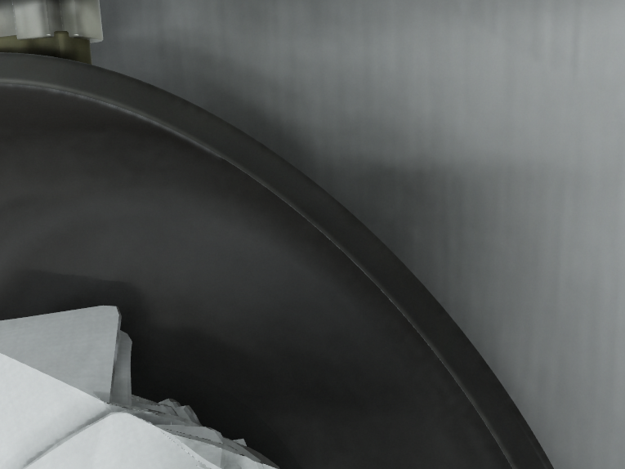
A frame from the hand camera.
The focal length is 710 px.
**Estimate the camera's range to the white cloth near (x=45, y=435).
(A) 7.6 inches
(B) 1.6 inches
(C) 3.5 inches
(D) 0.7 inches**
(A)

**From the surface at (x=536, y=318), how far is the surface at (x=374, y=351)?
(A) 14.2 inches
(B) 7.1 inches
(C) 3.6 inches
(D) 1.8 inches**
(D)

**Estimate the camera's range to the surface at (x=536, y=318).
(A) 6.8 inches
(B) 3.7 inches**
(A)

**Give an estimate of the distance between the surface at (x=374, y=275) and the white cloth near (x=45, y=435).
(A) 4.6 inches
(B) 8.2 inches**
(A)

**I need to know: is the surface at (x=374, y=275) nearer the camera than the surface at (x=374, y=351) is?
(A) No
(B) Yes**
(B)

